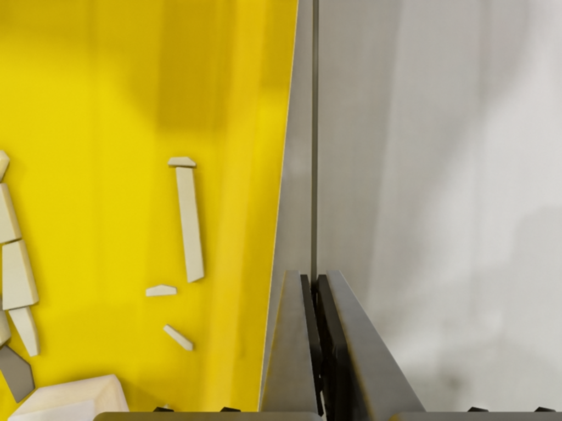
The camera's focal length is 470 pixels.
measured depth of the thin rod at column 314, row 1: 11.6 cm
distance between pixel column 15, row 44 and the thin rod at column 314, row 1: 13.0 cm
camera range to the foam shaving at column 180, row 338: 19.2 cm
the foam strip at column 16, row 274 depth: 18.6 cm
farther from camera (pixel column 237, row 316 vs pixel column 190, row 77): pixel column 190, row 77
